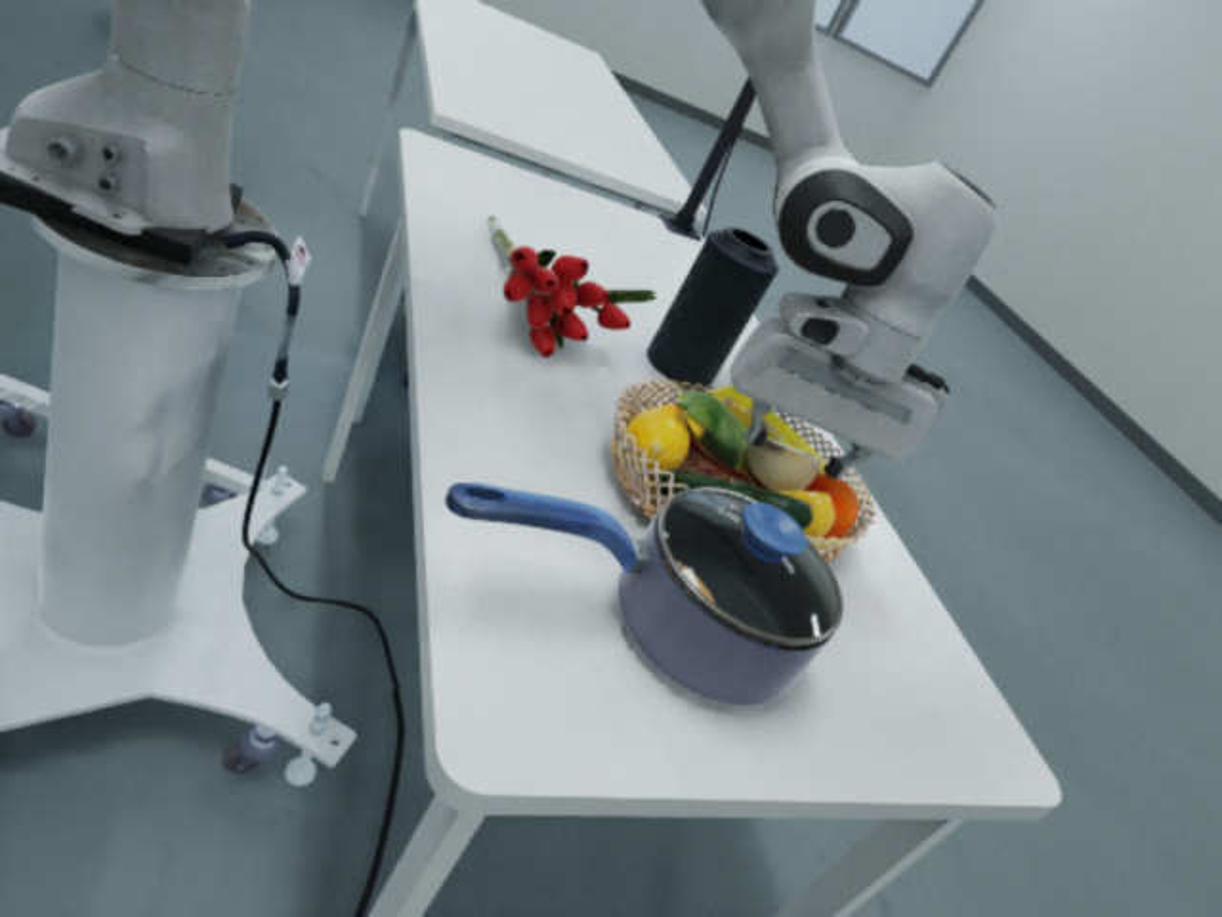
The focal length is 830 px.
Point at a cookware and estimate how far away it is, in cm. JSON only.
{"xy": [751, 547], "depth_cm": 67.1}
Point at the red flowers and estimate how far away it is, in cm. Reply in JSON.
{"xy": [556, 293], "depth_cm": 95.9}
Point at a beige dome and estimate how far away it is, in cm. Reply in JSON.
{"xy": [776, 457], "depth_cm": 83.8}
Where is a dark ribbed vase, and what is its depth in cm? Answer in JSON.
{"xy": [730, 285], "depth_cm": 101.3}
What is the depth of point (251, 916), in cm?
109.8
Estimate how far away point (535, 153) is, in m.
1.624
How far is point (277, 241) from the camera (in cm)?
89.6
